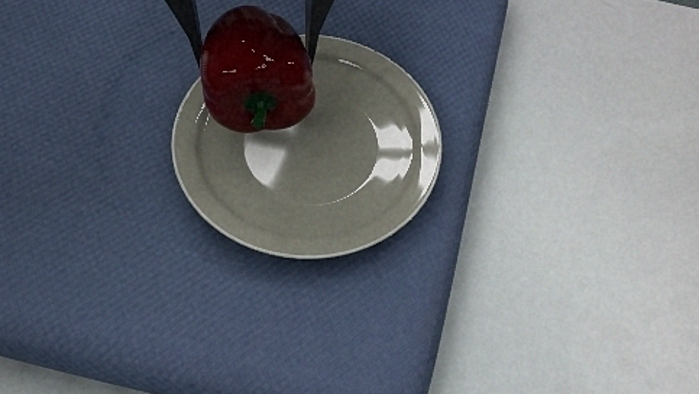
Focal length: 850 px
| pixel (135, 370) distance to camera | 55.5 cm |
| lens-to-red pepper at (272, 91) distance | 56.6 cm |
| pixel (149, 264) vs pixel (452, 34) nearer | Pixel (149, 264) |
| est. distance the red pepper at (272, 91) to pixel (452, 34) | 20.1 cm |
